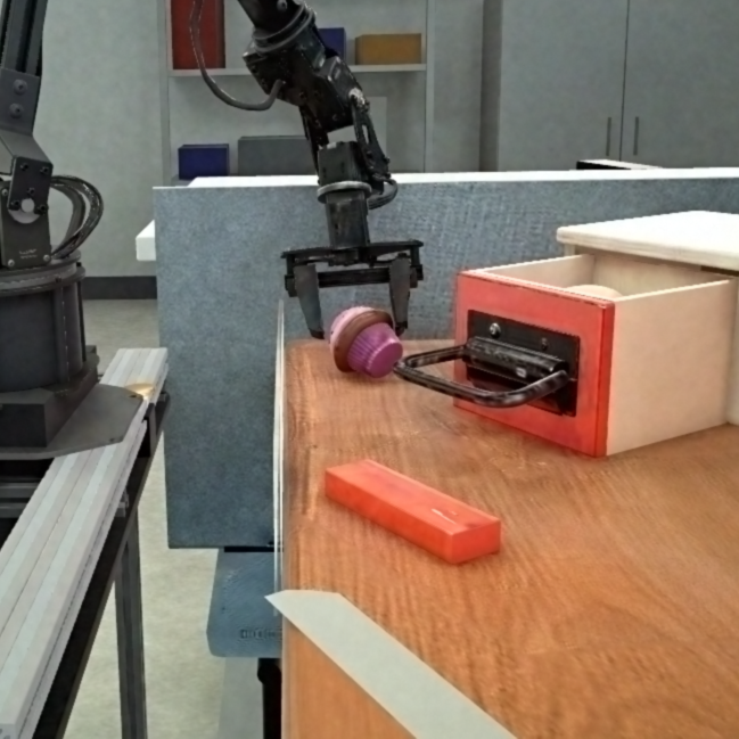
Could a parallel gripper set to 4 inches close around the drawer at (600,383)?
no
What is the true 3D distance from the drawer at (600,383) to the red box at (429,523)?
roughly 6.3 inches
